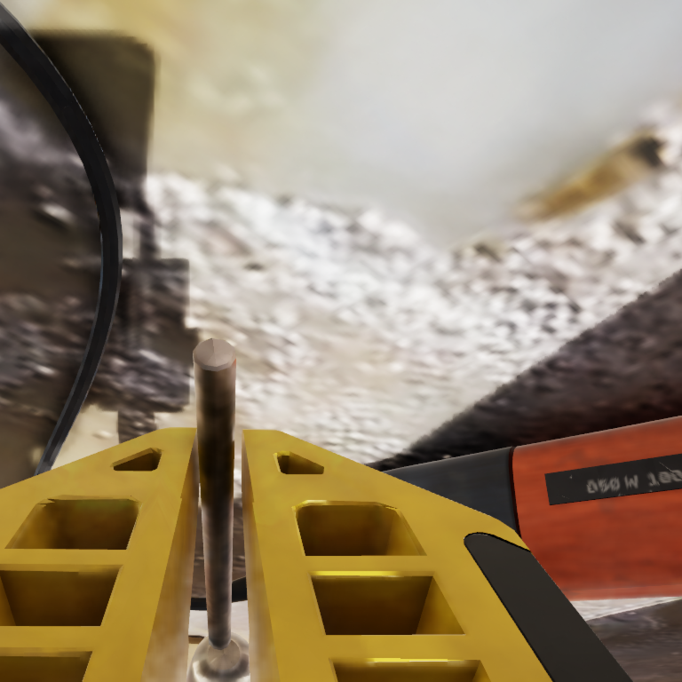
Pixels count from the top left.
how much to nudge the hand left or right for the black cable at (54, 95)
Answer in centimetres. Reply in plain English.
Just about 3.9 centimeters left.
How far must the end effector move forward until its tips are level with the black cable at (54, 95)? Answer in centimetres. Reply in plain English.
9.6 centimeters ahead.
